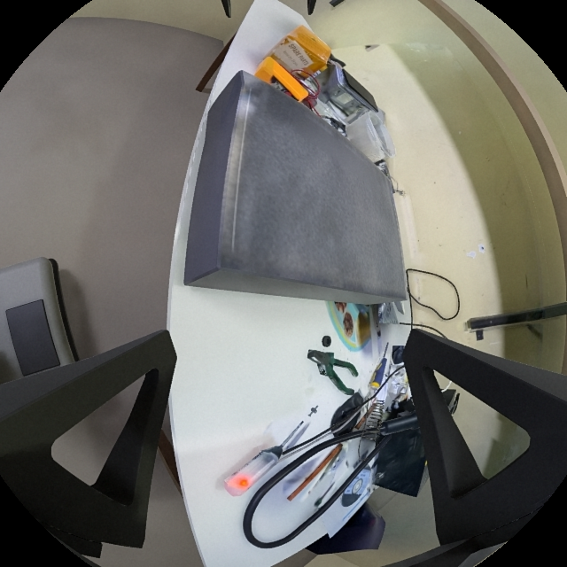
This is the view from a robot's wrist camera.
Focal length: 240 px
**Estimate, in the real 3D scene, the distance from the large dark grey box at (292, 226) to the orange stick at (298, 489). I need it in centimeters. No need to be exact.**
39cm

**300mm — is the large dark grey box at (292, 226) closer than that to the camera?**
yes

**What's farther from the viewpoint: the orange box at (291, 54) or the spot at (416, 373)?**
the orange box at (291, 54)

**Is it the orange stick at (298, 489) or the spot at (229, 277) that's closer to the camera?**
the spot at (229, 277)

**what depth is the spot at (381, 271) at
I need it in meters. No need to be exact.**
0.32m

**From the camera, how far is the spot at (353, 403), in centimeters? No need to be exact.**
39cm

